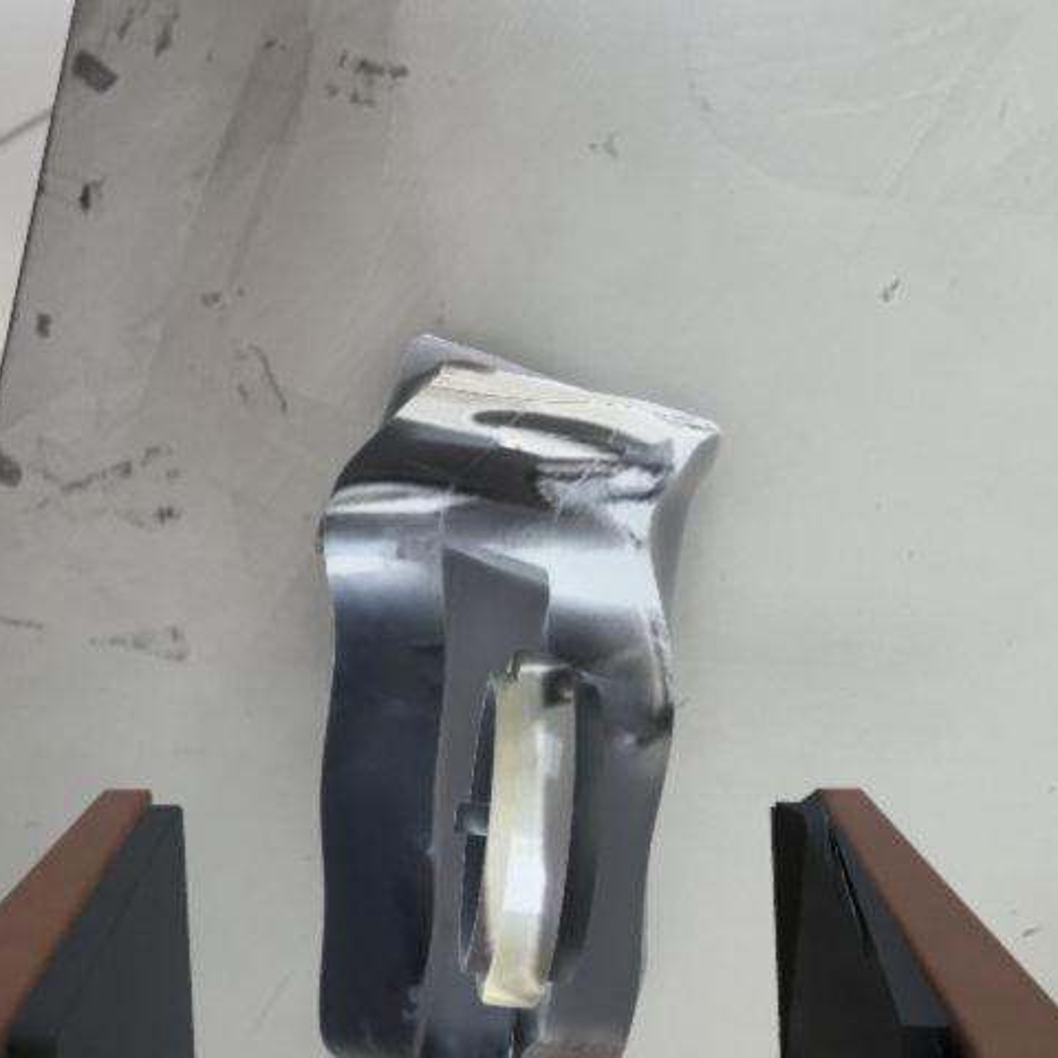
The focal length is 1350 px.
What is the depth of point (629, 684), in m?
0.337
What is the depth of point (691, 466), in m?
0.337
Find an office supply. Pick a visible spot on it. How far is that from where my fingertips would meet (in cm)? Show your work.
Where the fingertips would meet: at (483, 933), depth ≈ 12.0 cm
Office supply: at (516, 898), depth ≈ 29.6 cm
Forward = object depth - fingertip depth = 29.6 - 12.0 = 17.6 cm
Right of the fingertips ≈ 0.7 cm
Down from the fingertips ≈ 4.5 cm
Distance = √(forward² + right² + down²) = √(17.6² + 0.7² + 4.5²) = 18.2 cm
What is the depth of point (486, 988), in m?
0.317
